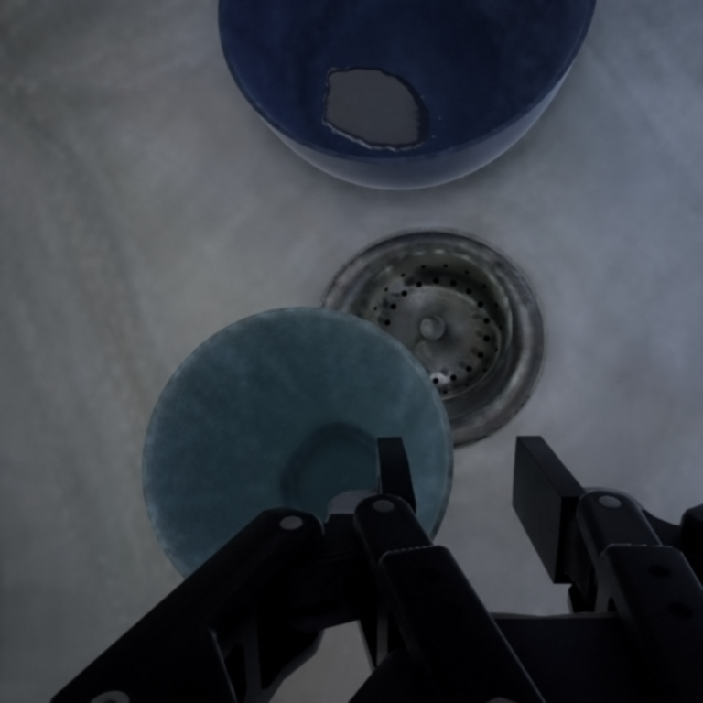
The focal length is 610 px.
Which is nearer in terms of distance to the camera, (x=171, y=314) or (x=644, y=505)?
(x=644, y=505)

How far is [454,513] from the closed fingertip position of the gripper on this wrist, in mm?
125

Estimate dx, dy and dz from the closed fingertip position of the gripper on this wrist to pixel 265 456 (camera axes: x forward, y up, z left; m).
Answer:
(0.096, -0.013, 0.066)

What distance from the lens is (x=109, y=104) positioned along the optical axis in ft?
1.179

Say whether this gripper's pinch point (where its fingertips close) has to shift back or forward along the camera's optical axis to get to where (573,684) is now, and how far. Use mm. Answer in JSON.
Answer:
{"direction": "back", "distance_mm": 89}

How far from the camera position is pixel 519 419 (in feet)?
0.959

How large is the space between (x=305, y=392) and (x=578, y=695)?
0.181 m

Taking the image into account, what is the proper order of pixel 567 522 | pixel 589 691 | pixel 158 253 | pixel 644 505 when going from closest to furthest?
pixel 589 691 → pixel 567 522 → pixel 644 505 → pixel 158 253

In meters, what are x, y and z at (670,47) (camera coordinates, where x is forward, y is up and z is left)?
(0.298, 0.149, -0.156)

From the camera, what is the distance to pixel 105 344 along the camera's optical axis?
1.035ft

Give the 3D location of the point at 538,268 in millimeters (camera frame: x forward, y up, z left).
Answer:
(306, 42, -94)

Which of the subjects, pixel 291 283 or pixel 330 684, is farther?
pixel 291 283

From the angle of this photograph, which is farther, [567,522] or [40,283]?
[40,283]

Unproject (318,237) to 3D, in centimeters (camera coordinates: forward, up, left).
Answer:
(32.7, 6.1, 1.8)

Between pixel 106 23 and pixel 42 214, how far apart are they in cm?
11.8

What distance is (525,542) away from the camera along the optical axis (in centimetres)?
27.6

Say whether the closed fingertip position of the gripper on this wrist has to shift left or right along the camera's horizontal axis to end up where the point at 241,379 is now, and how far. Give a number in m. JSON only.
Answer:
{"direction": "left", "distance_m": 0.068}

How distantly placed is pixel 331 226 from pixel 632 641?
10.64 inches

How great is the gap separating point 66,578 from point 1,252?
6.39 inches

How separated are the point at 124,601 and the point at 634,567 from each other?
0.764ft

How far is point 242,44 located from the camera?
0.985ft

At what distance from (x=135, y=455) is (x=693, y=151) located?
308mm

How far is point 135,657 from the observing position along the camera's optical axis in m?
0.083

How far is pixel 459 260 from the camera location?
12.27 inches

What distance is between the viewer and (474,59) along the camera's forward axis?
326 mm

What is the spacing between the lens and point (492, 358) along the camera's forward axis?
0.311 meters

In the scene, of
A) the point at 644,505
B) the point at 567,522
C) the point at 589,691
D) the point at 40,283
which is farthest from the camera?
the point at 40,283
